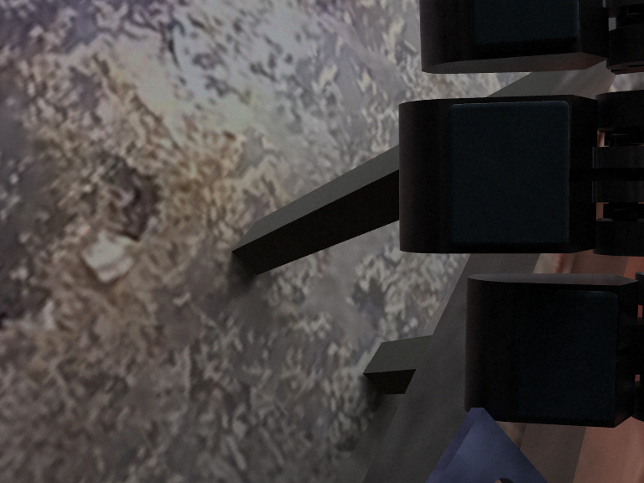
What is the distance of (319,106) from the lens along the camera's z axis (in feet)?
3.69

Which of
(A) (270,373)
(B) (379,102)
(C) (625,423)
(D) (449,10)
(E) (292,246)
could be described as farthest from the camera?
(B) (379,102)

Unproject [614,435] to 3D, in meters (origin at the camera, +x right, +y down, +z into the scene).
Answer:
(0.084, 0.056, 0.205)

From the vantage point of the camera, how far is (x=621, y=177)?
116 mm

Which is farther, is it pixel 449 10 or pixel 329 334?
pixel 329 334

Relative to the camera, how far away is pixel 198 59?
103.4 centimetres

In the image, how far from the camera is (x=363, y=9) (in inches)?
47.73

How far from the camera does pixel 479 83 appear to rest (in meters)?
1.32

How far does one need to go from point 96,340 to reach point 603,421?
0.84 meters

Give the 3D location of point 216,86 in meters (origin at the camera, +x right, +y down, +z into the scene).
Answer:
(-0.153, -0.225, 1.040)

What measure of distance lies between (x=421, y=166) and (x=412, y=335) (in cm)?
103.2

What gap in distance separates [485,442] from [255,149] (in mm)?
955

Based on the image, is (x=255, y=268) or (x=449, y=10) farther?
(x=255, y=268)

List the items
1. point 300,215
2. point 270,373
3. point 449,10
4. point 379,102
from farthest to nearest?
point 379,102
point 270,373
point 300,215
point 449,10

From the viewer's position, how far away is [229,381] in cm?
95.8

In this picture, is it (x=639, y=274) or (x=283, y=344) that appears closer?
(x=639, y=274)

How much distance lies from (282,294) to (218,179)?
0.19m

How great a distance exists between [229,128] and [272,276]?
223 millimetres

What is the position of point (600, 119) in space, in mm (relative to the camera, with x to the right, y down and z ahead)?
(46, -20, 117)

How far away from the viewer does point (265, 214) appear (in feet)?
3.40

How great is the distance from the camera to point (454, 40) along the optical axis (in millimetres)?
110

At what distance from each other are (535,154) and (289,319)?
0.93 metres

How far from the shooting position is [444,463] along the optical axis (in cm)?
11.5
